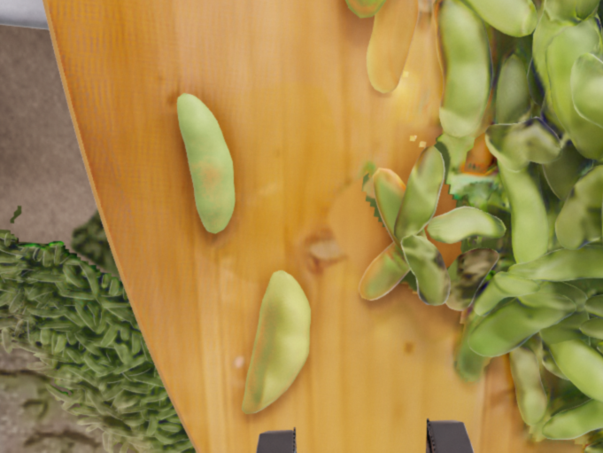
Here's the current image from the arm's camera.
the green edamame pod @ (273, 350) distance from viewpoint (cm): 22.9
true width of the green edamame pod @ (273, 350) (cm): 1.8
